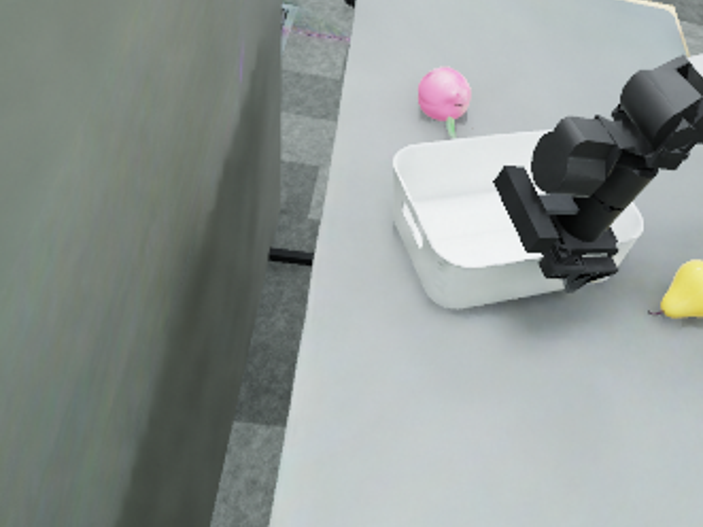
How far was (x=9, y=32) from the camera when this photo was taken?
51.9cm

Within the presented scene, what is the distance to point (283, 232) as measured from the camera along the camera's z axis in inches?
81.02

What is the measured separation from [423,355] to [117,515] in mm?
365

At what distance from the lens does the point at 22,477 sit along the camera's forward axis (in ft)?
1.984

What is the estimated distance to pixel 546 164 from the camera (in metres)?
0.706

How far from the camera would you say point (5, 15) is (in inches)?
20.15

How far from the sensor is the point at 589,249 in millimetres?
779

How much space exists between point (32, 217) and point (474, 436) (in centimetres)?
45.3

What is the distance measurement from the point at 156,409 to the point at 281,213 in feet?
3.802

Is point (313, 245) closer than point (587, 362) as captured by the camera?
No

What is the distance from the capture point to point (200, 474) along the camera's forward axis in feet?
4.440

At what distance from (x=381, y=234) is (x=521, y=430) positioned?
1.027 feet

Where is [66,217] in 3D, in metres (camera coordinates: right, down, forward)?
(-0.207, -0.032, 0.639)

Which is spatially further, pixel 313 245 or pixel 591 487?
pixel 313 245

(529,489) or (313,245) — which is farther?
(313,245)

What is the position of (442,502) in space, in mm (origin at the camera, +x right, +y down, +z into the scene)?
(92, 235, 739)

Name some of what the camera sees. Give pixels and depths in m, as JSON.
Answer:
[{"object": "pink peach", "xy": [444, 100], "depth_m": 1.103}]

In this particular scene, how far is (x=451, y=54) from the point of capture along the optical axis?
1266mm
